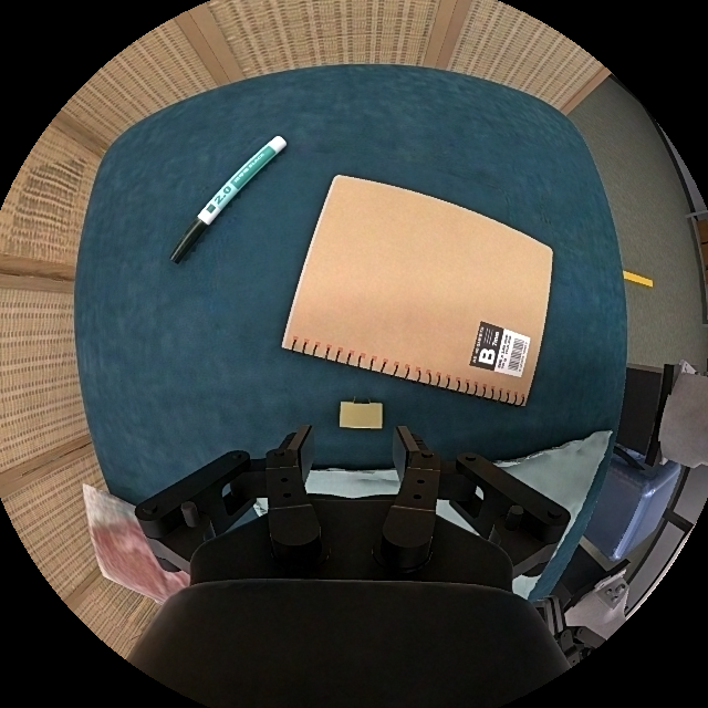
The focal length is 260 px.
Q1. Estimate the camera's range to the point at (145, 385).
A: 0.645 m
B: 0.361 m
C: 1.149 m
D: 0.203 m
A1. D

Q2. Along the viewing direction, how far away is the point at (61, 304)?
A: 0.330 m
B: 0.186 m
C: 0.104 m
D: 0.059 m
A2. A

Q3. need distance the point at (457, 509) to the brown spiral notebook near (426, 274)
A: 0.074 m
B: 0.051 m
C: 0.108 m
D: 0.157 m
A3. D

Q4. Quick one: depth of the brown spiral notebook near (426, 274)?
A: 0.347 m
B: 0.187 m
C: 0.054 m
D: 0.101 m
A4. B

Q5. Checking: how far is the gold binder clip near (352, 416) from my camera right now?
A: 0.196 m
B: 0.280 m
C: 0.137 m
D: 0.095 m
A5. A

Q6. Estimate the real-world distance between the point at (242, 163) and the gold binder clip near (352, 416).
A: 0.884 m
B: 0.249 m
C: 0.132 m
D: 0.469 m
A6. B

Q7. Check: the point at (404, 414) nearer than 0.3 m to camera?
A: No
B: Yes
A7. B

